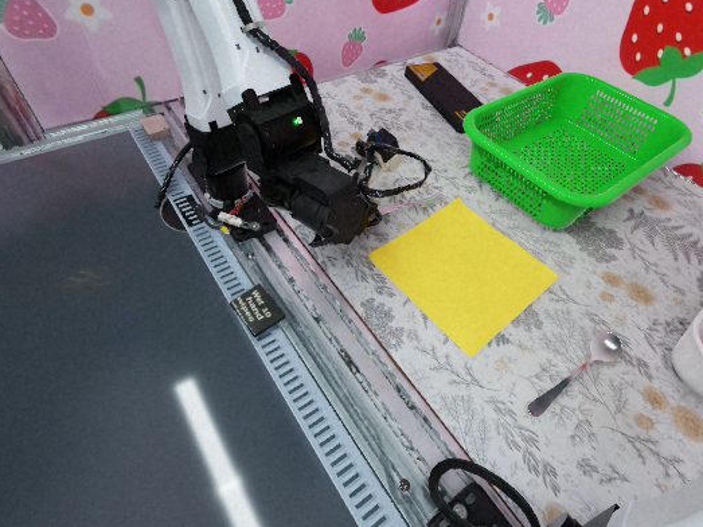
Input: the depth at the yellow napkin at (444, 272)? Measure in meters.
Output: 0.592 m
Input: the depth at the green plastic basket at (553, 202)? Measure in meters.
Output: 0.606 m
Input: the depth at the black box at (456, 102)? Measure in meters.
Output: 0.842 m
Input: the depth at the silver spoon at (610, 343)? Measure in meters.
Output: 0.531 m
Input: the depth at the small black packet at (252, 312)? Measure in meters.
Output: 0.515 m
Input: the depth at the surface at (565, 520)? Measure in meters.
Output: 0.303 m
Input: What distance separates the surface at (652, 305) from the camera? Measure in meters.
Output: 0.582 m
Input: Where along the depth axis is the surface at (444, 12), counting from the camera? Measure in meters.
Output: 1.048 m
